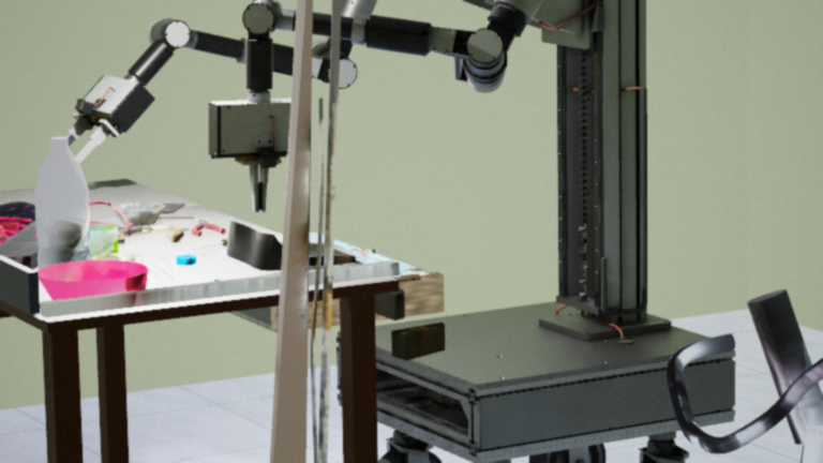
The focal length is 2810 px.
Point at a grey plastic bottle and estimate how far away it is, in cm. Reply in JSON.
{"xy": [66, 234], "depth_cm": 423.0}
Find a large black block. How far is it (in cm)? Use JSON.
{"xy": [268, 248], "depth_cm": 427.8}
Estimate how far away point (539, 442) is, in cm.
480.9
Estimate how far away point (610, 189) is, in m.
5.023
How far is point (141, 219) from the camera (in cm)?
467.2
